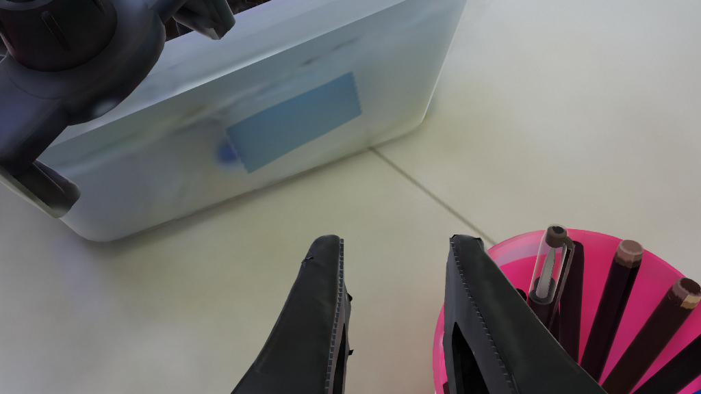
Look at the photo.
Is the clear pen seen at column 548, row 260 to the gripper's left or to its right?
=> Right.
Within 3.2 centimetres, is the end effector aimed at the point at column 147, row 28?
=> No.
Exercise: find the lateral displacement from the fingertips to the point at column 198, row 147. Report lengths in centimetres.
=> Left by 9.1 centimetres.
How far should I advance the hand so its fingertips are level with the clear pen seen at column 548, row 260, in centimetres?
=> 9.3 centimetres.
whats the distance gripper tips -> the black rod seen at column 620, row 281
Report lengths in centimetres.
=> 17.5 centimetres.
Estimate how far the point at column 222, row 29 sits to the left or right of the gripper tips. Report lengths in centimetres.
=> Left by 4.6 centimetres.
